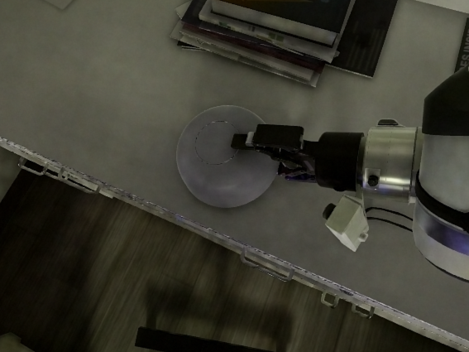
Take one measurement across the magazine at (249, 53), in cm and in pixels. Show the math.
True span ≈ 27.1 cm
Endpoints: (180, 29), (312, 76)
Span in pixels = √((312 − 180)² + (76 − 29)²) = 140 px
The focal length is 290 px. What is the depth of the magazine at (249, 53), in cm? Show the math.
Depth = focal length × true span ÷ span in pixels = 290 × 27.1 ÷ 140 = 56.1 cm
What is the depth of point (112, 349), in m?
1.209
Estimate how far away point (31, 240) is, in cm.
136.6
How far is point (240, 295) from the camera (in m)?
1.238
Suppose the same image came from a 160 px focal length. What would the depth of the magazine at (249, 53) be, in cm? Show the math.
Depth = focal length × true span ÷ span in pixels = 160 × 27.1 ÷ 140 = 31.0 cm
